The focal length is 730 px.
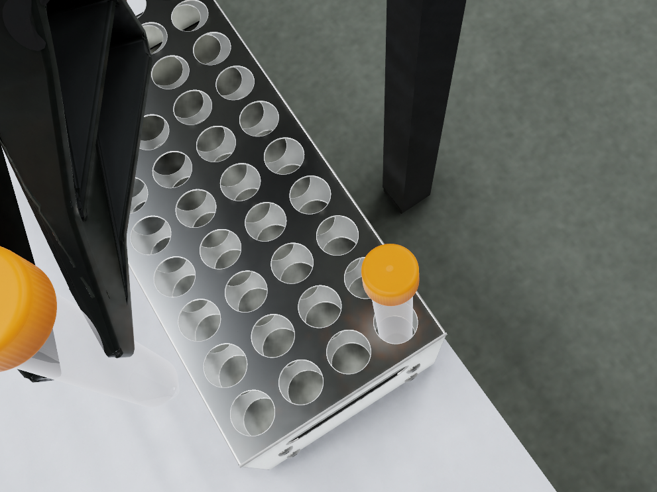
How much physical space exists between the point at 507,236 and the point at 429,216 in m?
0.120

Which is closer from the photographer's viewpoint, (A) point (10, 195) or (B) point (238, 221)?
(A) point (10, 195)

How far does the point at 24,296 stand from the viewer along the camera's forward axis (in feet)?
0.396

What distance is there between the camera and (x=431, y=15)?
651 millimetres

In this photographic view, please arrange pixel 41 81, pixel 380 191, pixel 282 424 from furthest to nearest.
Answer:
pixel 380 191 > pixel 282 424 > pixel 41 81

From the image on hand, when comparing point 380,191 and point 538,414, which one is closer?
point 538,414

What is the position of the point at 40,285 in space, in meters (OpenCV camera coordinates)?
(-0.050, 0.007, 0.126)

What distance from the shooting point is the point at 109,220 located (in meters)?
0.170

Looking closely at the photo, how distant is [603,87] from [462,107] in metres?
0.224

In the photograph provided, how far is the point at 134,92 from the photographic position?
0.579 feet

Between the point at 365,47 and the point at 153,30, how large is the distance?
82.5cm

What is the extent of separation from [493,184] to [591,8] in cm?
35.4

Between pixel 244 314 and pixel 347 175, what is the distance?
83.6 cm

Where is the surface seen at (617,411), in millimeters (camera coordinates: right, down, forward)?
(398, 228, 1001)

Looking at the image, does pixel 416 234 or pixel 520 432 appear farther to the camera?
pixel 416 234

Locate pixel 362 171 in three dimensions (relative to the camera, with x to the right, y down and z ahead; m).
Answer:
(0.054, -0.116, 1.136)

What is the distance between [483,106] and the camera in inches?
45.45

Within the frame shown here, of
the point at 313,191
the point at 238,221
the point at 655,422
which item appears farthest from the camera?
the point at 655,422

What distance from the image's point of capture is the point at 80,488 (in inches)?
14.60

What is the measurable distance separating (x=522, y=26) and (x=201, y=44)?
89.2cm

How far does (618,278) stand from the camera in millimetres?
1056

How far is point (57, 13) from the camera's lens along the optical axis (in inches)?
6.17

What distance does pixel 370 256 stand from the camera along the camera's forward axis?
0.866 feet
